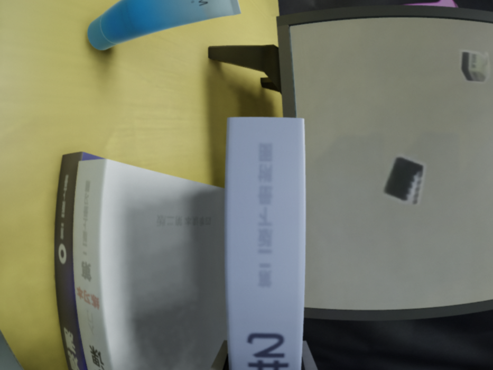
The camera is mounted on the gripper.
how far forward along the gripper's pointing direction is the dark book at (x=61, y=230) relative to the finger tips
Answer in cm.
0.6 cm
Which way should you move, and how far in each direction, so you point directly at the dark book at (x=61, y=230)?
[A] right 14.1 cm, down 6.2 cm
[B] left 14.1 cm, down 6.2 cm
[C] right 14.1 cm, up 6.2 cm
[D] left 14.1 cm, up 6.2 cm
D
